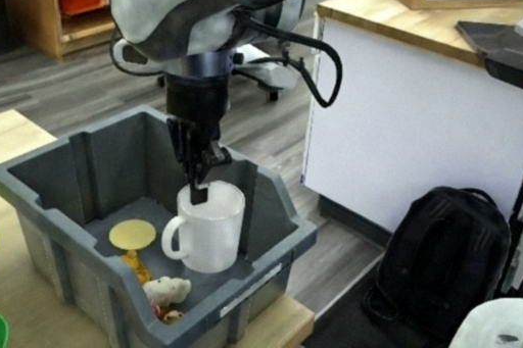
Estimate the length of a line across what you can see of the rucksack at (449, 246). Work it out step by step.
Physical size ~ 48.9 cm
Edge pixels: (415, 326), (475, 188)
Size in pixels = sqrt((475 - 415)**2 + (326 - 188)**2) = 150 px
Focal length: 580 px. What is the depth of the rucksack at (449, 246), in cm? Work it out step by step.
Distance = focal length * physical size / size in pixels = 580 * 48.9 / 150 = 189.1 cm
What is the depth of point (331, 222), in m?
2.374
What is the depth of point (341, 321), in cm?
193.5
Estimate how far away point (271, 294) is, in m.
0.800
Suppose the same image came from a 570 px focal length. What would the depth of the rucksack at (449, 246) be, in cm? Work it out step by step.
Distance = focal length * physical size / size in pixels = 570 * 48.9 / 150 = 185.8 cm
